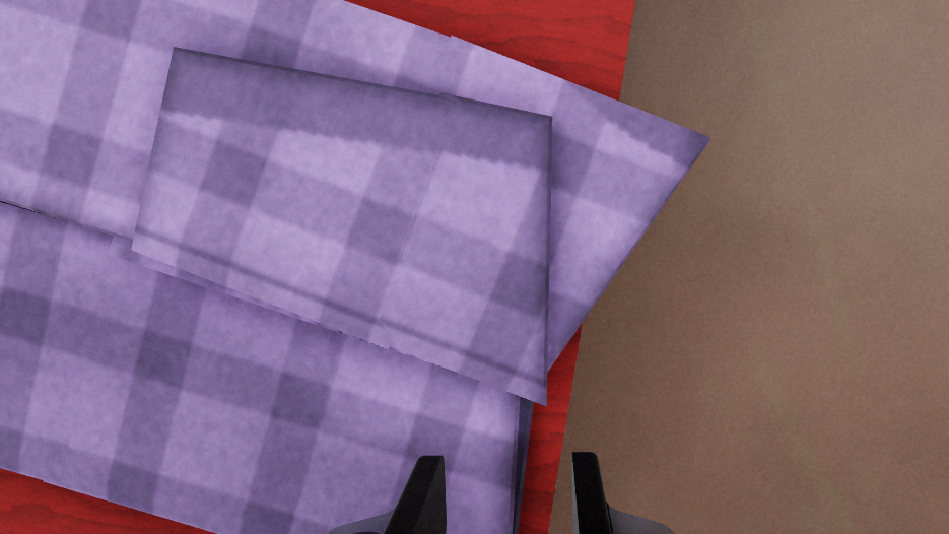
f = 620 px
left or right from the gripper to the spot at <21, 107>:
left
distance from camera to the spot at <139, 217> (cm):
16.0
lateral correction for the spot at <139, 217> (cm; count right as positive):
-9.6
hand-cam up/down offset from the gripper axis to the spot at <21, 107> (cm; positive means down):
-9.7
forward gap from the jaw tips along the gripper's axis to the spot at <21, 107> (cm):
1.1
in-hand camera vertical offset from the gripper's centerline to the spot at <139, 217> (cm; use signs: + is down):
-6.8
